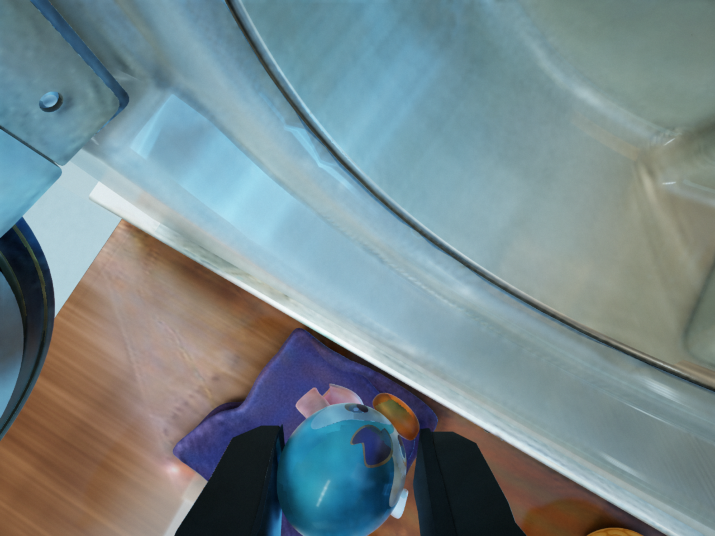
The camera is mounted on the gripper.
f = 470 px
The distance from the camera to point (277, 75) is 4.7 in.
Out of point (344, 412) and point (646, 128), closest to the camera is point (344, 412).
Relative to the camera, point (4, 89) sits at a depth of 3.3 in.
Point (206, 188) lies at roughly 5.4 in from the camera.
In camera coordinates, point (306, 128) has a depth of 5.3 in.
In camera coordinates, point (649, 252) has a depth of 7.1 in.
